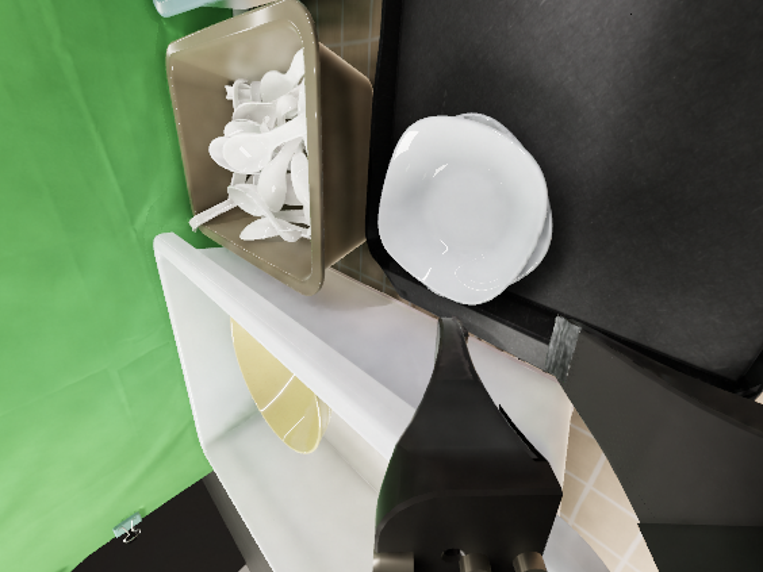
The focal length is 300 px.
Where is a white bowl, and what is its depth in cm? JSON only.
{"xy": [455, 217], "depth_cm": 24.2}
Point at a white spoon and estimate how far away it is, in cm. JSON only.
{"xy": [245, 202], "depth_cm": 39.8}
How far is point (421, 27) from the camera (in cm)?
23.6
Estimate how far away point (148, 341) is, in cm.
43.7
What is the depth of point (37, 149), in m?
0.311
